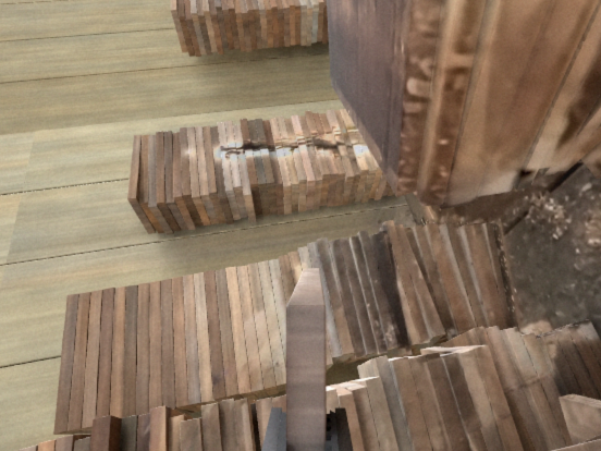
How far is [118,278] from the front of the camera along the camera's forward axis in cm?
60.1

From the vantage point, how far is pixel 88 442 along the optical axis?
28.7 centimetres

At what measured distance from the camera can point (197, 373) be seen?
396mm

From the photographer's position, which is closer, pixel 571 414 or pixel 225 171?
pixel 571 414

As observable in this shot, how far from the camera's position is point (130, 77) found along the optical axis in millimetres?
863

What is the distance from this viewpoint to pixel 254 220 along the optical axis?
64.8cm

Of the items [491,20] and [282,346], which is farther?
[282,346]

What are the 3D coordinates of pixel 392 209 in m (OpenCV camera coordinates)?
(0.174, -0.029, 0.678)

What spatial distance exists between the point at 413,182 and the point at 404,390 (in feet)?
0.662

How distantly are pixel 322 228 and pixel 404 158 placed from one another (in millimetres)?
496

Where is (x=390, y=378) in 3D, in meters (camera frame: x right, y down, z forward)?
(0.077, 0.132, 0.305)

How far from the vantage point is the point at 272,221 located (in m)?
0.661

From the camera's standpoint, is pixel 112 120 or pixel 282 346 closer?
pixel 282 346

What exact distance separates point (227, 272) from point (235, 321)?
0.063 metres

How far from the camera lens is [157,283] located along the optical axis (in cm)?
44.8

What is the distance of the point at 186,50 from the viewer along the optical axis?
32.96 inches

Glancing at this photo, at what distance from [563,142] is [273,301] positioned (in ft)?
1.117
